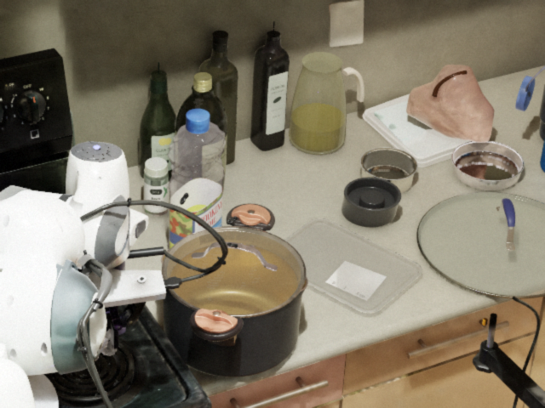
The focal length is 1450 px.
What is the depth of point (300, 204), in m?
2.683
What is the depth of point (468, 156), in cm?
283.2
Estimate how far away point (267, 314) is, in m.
2.227
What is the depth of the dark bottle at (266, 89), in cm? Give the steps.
Actual span ~ 6.7 cm
Opposite edges: (252, 89), (286, 91)
Span in pixels = sqrt((286 - 252)**2 + (91 - 89)**2) = 34 px
Distance = focal length * actual span / span in pixels = 1450 * 6.7 / 34 = 285.7 cm
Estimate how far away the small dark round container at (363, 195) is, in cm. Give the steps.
Actual span ~ 9.9 cm
Opposite edges: (343, 198), (397, 206)
Span in pixels = sqrt((397 - 343)**2 + (206 - 198)**2) = 55 px
Distance = focal length * actual span / span in pixels = 1450 * 9.9 / 55 = 261.0 cm
